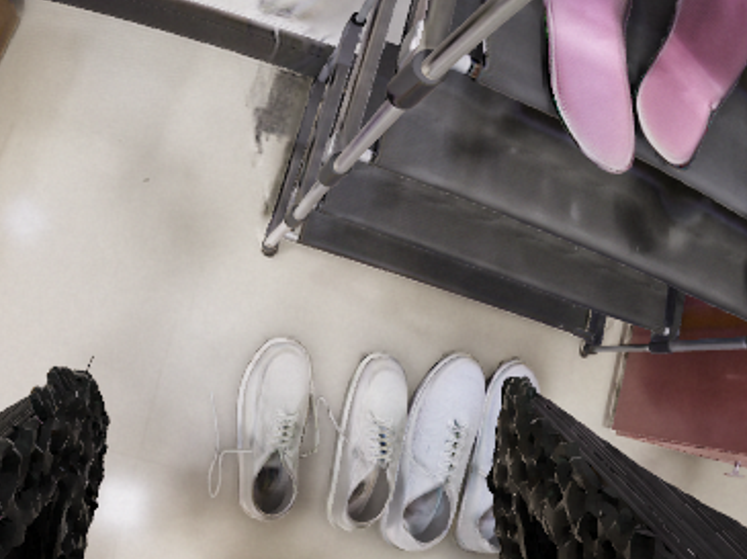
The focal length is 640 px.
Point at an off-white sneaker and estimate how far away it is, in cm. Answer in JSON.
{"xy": [365, 471], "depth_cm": 78.3}
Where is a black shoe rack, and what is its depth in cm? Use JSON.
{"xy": [477, 199], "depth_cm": 52.9}
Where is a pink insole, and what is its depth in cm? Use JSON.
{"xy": [580, 74], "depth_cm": 34.7}
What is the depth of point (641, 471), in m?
0.064
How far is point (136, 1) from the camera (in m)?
0.789
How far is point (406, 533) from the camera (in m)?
0.797
